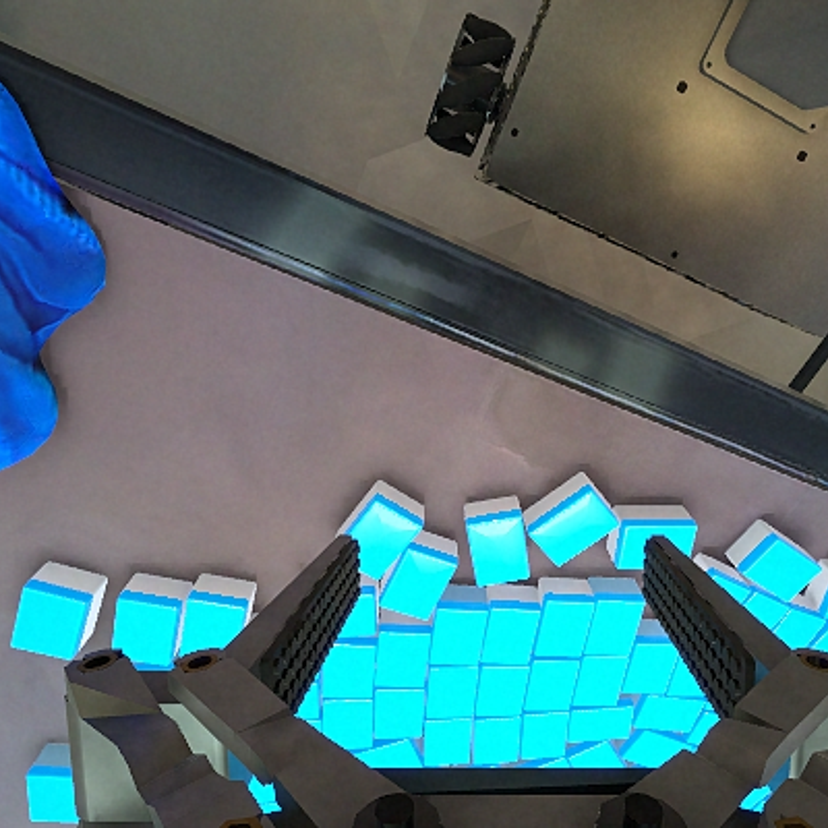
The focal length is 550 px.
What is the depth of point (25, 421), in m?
0.29
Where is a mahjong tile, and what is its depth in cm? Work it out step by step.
Location: (787, 562)
Opposite edges: (743, 534), (803, 589)
Apparent size = sqrt((803 - 743)^2 + (589 - 534)^2) = 81 px
Physical size: about 5.7 cm
Depth = focal length * physical size / apparent size = 550 * 5.7 / 81 = 38.7 cm
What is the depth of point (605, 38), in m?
0.64
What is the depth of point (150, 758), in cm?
7.8
